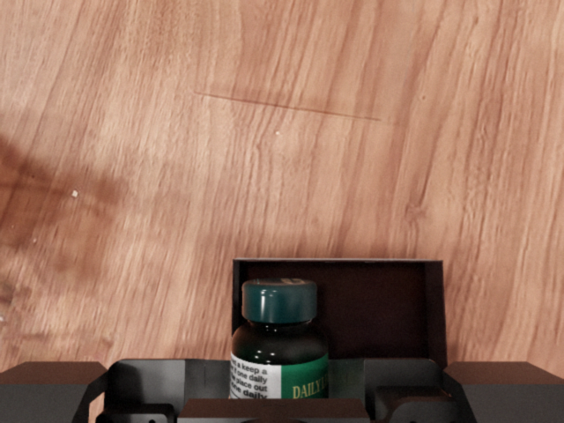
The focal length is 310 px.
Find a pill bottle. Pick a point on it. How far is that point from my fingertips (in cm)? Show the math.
Where the fingertips would meet: at (278, 367), depth ≈ 17.9 cm
Pill bottle: at (274, 348), depth ≈ 13.7 cm
Forward = object depth − fingertip depth = 13.7 − 17.9 = -4.2 cm
Right of the fingertips ≈ -0.1 cm
Down from the fingertips ≈ -3.0 cm
Distance = √(forward² + right² + down²) = √((-4.2)² + (-0.1)² + (-3.0)²) = 5.2 cm
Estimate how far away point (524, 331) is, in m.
0.199
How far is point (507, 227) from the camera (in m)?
0.206
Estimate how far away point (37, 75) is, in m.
0.218
